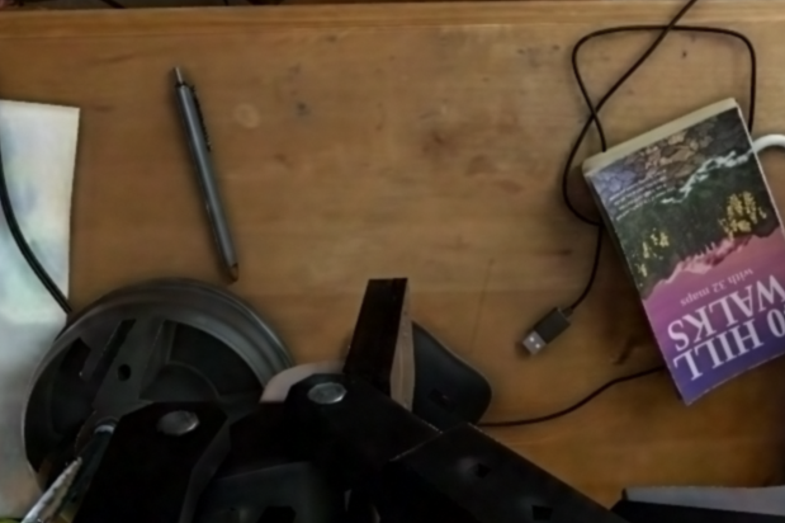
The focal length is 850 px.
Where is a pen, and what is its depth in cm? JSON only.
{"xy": [188, 100], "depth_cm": 54.4}
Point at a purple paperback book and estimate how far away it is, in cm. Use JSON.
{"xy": [723, 241], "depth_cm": 55.4}
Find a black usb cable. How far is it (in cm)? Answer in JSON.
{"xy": [534, 344], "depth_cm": 57.5}
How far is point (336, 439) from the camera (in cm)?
10.2
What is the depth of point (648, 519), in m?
0.09
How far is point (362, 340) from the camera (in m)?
0.13
